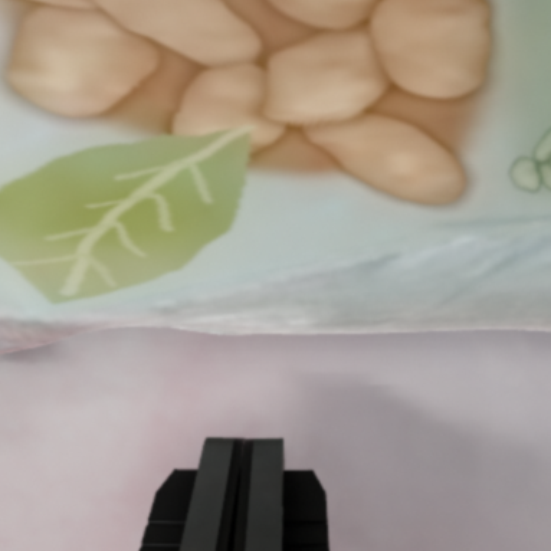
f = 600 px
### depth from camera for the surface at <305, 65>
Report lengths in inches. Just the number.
3.2

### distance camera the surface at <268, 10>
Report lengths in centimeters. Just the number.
7.9

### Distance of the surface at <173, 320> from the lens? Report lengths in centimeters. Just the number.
10.6

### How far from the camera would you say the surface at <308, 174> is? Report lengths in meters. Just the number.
0.086

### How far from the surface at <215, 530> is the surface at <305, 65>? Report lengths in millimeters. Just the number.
65

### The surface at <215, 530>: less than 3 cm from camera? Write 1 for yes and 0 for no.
0

